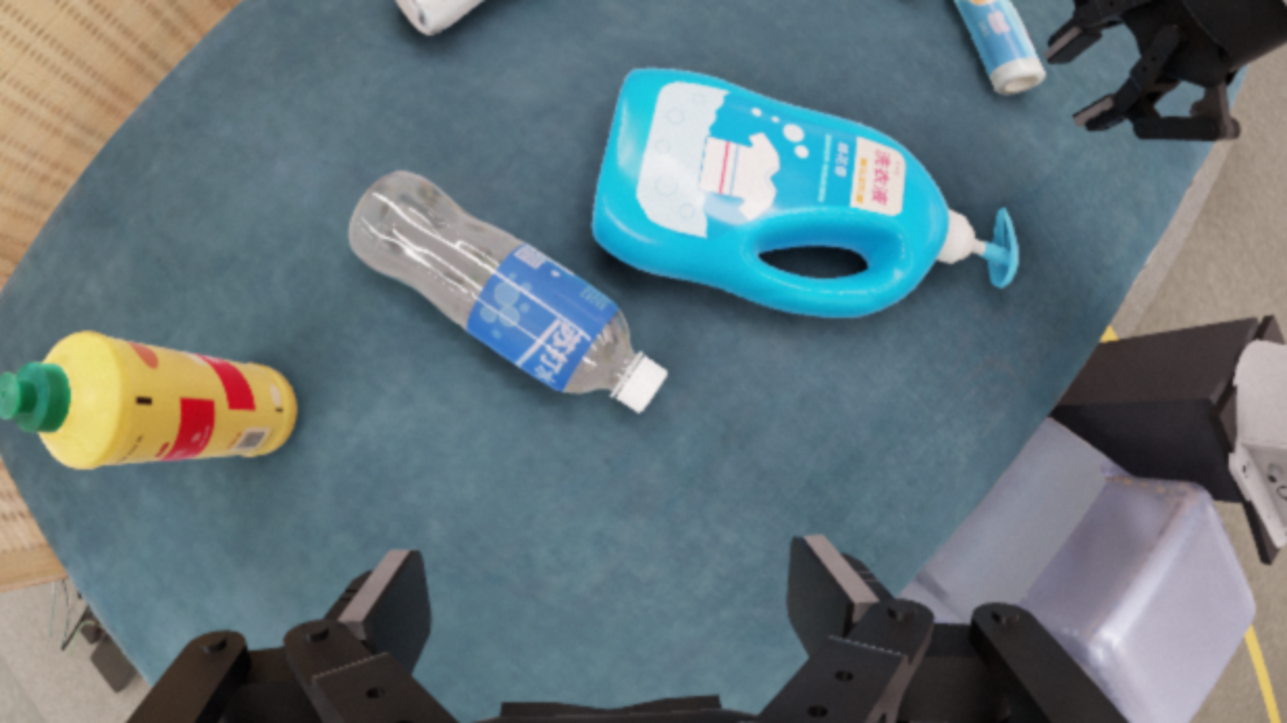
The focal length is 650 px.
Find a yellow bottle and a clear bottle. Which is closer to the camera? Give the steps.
Yellow bottle: pixel (179, 391), depth: about 26.6 cm
Clear bottle: pixel (406, 246), depth: about 34.9 cm
Compare the depths: 26.6 < 34.9
Closer to the camera: yellow bottle
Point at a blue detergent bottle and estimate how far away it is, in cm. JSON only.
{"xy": [786, 167], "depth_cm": 35.3}
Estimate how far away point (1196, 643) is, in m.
0.408
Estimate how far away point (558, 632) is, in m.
0.414
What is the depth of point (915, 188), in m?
0.361
